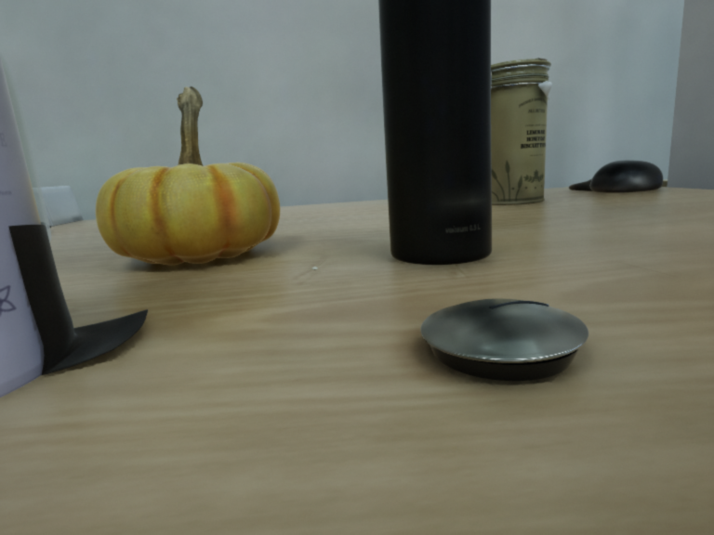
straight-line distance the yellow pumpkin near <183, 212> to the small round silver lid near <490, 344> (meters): 0.212
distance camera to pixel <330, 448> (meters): 0.095
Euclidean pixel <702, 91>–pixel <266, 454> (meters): 0.777
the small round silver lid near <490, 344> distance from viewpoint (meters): 0.117
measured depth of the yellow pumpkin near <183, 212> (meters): 0.264
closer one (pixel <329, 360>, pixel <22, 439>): pixel <22, 439>
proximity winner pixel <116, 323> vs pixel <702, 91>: pixel <116, 323>
